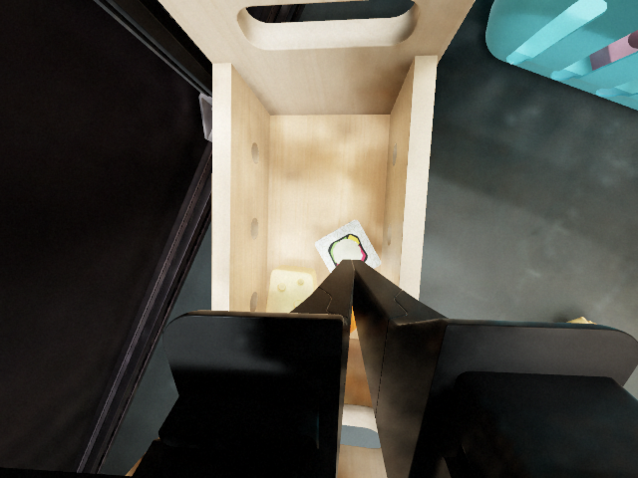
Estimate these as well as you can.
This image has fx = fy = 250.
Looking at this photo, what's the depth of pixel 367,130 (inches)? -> From the look of it, pixel 367,130 is 7.5 in from the camera.
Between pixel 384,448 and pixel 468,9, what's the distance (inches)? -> The straight-line distance between pixel 384,448 and pixel 468,9 is 5.9 in.
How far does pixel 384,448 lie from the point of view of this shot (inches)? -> Pixel 384,448 is at a depth of 2.6 in.
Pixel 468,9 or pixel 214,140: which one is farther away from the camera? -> As for pixel 468,9 and pixel 214,140, the farther away is pixel 214,140.
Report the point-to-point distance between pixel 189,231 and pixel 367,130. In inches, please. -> Pixel 189,231 and pixel 367,130 sit about 6.5 in from each other.
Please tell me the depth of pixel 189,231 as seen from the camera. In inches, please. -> Pixel 189,231 lies at roughly 8.2 in from the camera.
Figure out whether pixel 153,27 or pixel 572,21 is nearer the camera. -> Comparing pixel 572,21 with pixel 153,27, the nearer to the camera is pixel 153,27.
